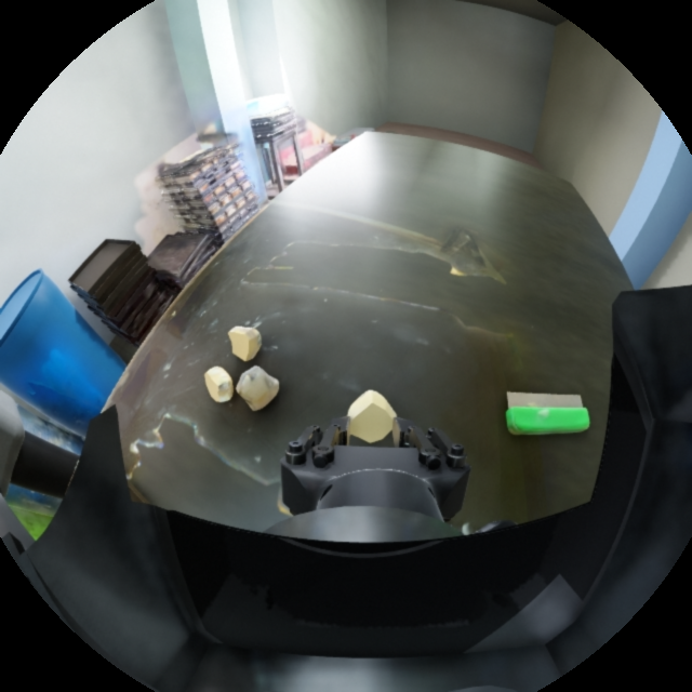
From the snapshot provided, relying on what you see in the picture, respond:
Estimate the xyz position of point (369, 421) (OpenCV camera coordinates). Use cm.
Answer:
(1.9, 6.1, 21.6)

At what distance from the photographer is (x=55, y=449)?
0.327m

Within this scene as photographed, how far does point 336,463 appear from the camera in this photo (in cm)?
12.1

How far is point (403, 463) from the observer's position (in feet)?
0.400

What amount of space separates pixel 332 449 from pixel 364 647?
0.378 feet

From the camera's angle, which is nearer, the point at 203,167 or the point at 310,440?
the point at 310,440

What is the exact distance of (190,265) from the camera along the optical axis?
1618mm

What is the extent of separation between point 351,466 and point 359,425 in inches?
3.95

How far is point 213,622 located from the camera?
13 mm

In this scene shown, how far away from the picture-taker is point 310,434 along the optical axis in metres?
0.144

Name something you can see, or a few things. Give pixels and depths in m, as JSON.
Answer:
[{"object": "green handled dough scraper", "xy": [571, 408], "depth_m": 0.255}, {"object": "pale cream chunk", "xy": [371, 427], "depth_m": 0.220}]

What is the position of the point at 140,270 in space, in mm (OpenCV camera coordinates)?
(-1203, -439, 1230)

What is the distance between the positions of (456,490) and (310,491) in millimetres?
65

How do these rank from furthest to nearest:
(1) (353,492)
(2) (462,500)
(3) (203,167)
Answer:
(3) (203,167) > (2) (462,500) > (1) (353,492)

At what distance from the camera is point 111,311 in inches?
44.39

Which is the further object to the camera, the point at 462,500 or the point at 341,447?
the point at 341,447

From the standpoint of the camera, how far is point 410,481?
0.086m

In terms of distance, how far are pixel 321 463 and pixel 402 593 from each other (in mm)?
110
